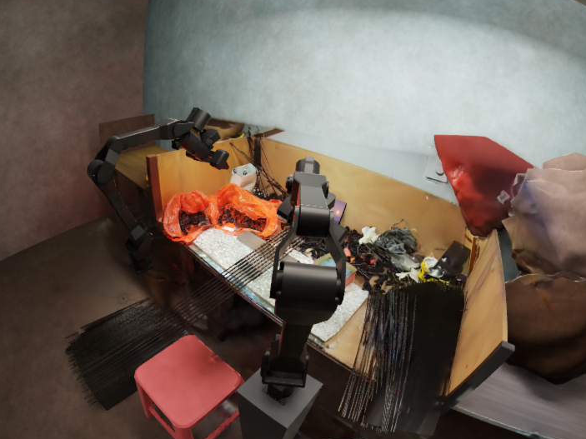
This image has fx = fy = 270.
<question>How much farther away does the grey cloth near (384, 242) sit than the red stool near (203, 380)? Report lengths in m. Reply in plain English.</question>
<answer>From the viewpoint, the grey cloth near (384, 242) is farther than the red stool near (203, 380) by approximately 0.226 m.</answer>
<question>How much farther away does pixel (117, 328) sit than pixel (219, 207)? Report lengths in m. Reply in plain English.</question>
<answer>From the viewpoint, pixel (117, 328) is farther than pixel (219, 207) by approximately 0.166 m.</answer>
<question>How much farther away does pixel (190, 379) sit than pixel (575, 185)? Report lengths in m. Reply in plain English.</question>
<answer>From the viewpoint, pixel (190, 379) is farther than pixel (575, 185) by approximately 0.321 m.</answer>
<question>How much farther away does pixel (199, 366) sit than pixel (289, 421)? Report lengths in m. Reply in plain English.</question>
<answer>From the viewpoint, pixel (199, 366) is farther than pixel (289, 421) by approximately 0.364 m.</answer>
<question>Depth of pixel (168, 218) from the viewer? Report lengths in m. Reply in plain English.</question>
<answer>Pixel (168, 218) lies at roughly 0.975 m from the camera.</answer>
<question>Compute the norm of the vector from the grey cloth near (384, 242) to the red stool near (203, 380). Report lengths in m. Reply in plain English.</question>
<answer>The distance of the grey cloth near (384, 242) from the red stool near (203, 380) is about 0.835 m.</answer>
